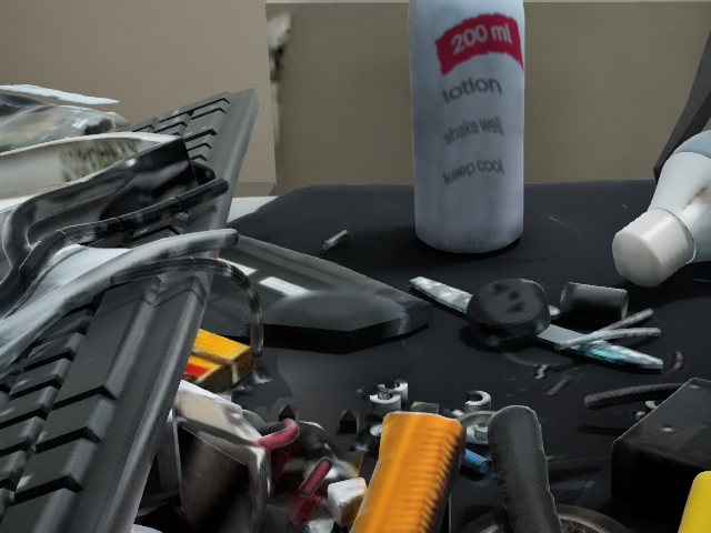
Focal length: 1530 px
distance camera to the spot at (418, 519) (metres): 0.413
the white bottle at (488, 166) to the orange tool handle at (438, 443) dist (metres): 0.209
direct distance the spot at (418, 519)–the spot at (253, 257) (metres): 0.241
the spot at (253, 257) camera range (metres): 0.635
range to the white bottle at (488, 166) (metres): 0.633
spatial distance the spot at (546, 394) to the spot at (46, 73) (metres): 1.355
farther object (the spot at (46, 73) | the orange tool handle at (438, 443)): spot at (46, 73)
